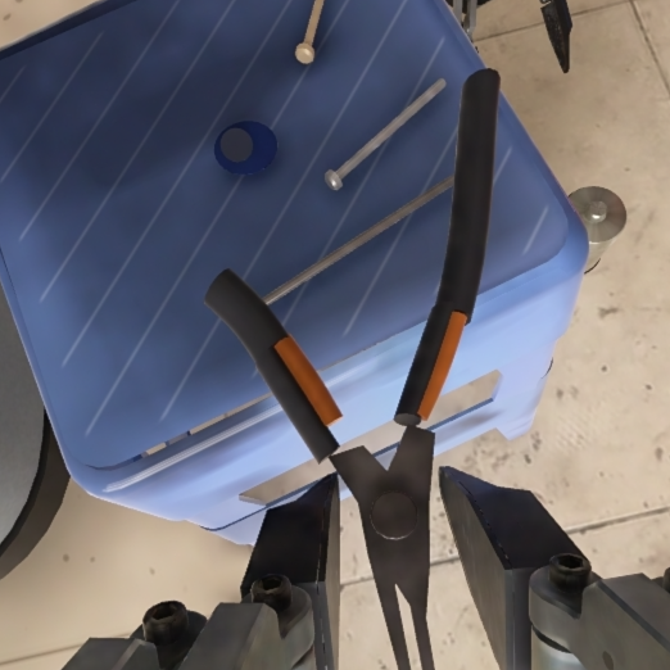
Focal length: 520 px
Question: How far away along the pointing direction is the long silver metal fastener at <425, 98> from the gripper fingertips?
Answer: about 10.8 centimeters

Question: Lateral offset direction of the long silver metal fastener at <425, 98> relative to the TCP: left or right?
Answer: right

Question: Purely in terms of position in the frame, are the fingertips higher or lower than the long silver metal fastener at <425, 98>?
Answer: lower

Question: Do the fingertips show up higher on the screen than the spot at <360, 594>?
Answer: yes

